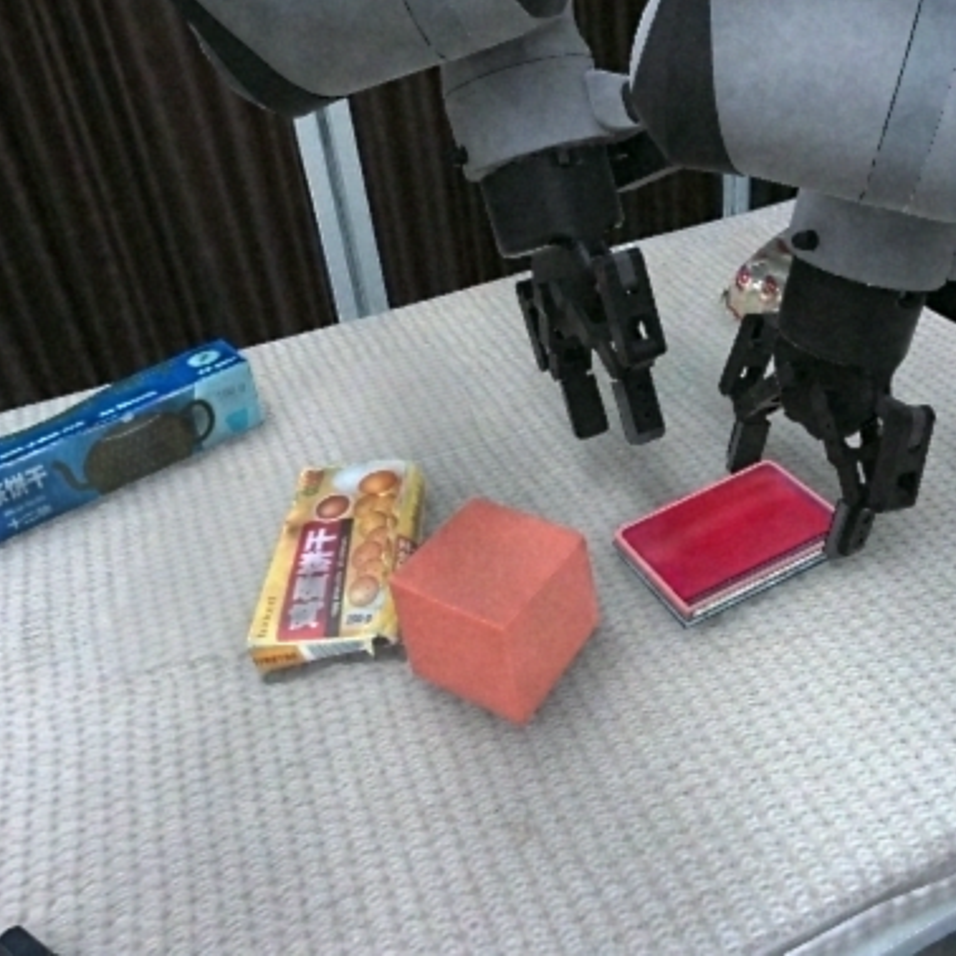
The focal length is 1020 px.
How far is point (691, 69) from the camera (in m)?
0.414
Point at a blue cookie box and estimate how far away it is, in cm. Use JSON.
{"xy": [140, 416], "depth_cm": 68.8}
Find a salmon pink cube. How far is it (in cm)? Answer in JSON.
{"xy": [522, 575], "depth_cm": 49.9}
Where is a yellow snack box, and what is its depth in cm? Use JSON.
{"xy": [302, 605], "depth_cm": 56.5}
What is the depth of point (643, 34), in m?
0.432
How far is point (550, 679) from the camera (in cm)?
52.2
